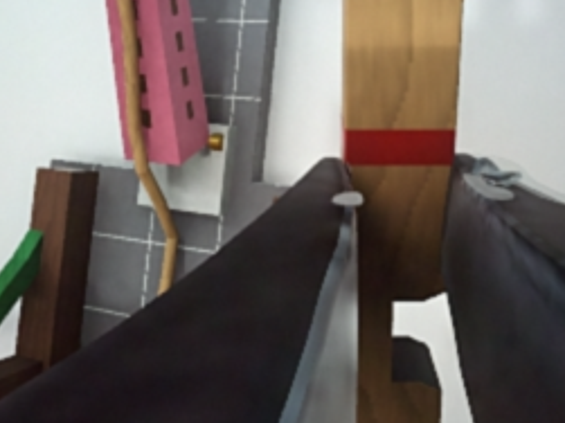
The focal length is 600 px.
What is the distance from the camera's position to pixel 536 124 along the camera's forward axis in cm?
21.8

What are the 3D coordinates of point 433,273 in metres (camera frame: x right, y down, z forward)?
(0.017, 0.007, 0.069)

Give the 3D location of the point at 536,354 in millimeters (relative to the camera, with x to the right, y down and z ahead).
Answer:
(18, 10, 43)

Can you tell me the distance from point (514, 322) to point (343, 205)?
1.6cm

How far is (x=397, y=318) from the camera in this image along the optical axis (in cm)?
24.1

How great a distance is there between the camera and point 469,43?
224mm

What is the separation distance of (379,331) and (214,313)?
0.134 feet

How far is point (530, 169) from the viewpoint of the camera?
0.220m

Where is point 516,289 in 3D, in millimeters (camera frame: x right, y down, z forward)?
(17, 6, 45)

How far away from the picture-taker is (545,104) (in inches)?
8.50

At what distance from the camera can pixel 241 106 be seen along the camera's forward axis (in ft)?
0.806

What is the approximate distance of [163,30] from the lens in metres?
0.202

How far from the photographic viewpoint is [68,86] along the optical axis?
0.954 feet

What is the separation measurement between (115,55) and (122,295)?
0.354ft

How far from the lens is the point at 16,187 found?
11.97 inches
